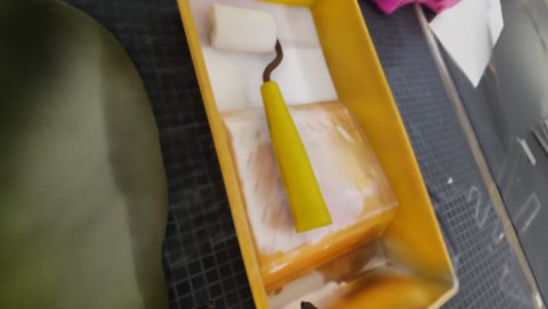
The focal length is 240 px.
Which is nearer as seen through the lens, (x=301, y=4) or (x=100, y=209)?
(x=100, y=209)

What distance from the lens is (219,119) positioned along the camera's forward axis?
137 millimetres

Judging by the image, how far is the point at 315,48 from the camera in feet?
0.817

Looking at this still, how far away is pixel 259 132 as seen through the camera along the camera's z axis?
0.182 m

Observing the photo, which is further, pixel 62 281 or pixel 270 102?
pixel 270 102

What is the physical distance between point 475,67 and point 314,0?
32.8 cm

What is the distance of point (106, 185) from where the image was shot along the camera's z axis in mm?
146

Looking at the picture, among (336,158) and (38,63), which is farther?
(336,158)

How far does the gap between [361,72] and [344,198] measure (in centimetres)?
11.8

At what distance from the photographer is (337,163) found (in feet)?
0.663

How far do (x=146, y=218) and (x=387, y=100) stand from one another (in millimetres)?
209

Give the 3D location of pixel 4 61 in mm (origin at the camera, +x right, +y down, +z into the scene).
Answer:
(-153, -53, 132)

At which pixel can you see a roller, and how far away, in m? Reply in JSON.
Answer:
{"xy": [283, 132], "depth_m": 0.167}

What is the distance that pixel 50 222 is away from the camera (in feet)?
0.412

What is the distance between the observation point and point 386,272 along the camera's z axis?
0.702ft

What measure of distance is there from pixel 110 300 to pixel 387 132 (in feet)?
0.758

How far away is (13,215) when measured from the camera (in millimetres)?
119

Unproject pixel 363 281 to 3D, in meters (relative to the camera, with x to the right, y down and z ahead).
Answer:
(0.078, 0.110, 0.206)
